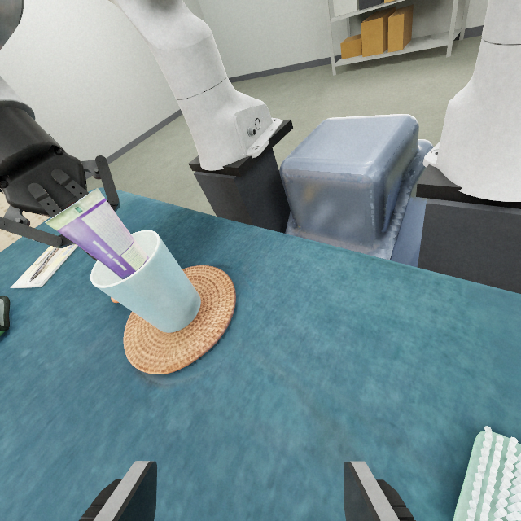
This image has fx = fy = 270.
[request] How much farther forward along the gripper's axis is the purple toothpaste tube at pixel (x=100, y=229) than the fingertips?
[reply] 14.7 cm
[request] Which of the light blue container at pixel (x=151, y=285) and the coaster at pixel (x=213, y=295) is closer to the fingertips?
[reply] the light blue container
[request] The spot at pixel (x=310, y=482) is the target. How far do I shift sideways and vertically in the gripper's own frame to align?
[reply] right 4.0 cm / down 7.3 cm
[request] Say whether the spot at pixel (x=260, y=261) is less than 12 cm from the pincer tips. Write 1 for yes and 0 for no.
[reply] 0
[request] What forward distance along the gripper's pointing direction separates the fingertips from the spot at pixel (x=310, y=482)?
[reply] 10.5 cm
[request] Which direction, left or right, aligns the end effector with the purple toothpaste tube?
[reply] left
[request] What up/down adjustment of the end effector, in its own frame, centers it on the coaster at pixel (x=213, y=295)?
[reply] up 5.3 cm
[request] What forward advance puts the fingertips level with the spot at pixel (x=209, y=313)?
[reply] 22.8 cm
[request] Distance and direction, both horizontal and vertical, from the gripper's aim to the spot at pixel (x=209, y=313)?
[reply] left 5.8 cm / up 3.4 cm
